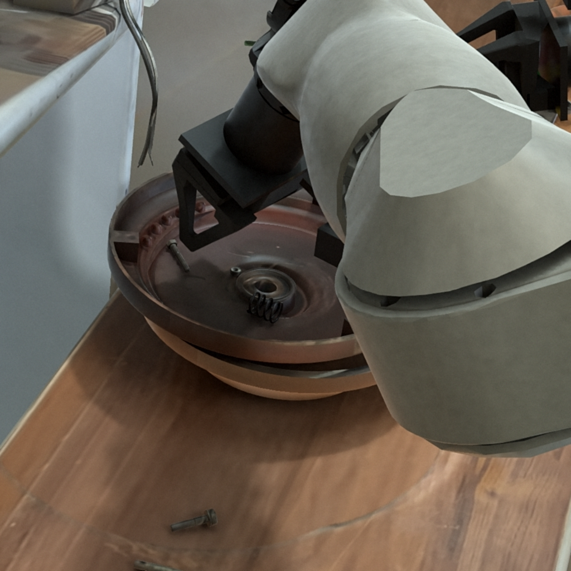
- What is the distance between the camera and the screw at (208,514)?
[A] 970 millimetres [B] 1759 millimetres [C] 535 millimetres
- [A]
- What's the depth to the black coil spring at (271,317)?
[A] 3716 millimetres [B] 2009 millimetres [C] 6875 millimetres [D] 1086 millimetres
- [D]
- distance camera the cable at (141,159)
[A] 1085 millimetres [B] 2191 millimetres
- [A]
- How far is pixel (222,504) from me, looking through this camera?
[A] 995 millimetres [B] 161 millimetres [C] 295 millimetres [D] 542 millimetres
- [A]
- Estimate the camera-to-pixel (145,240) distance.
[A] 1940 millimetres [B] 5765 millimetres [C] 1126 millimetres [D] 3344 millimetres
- [C]
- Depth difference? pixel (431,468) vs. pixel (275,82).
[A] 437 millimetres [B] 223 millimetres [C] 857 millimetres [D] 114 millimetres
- [B]
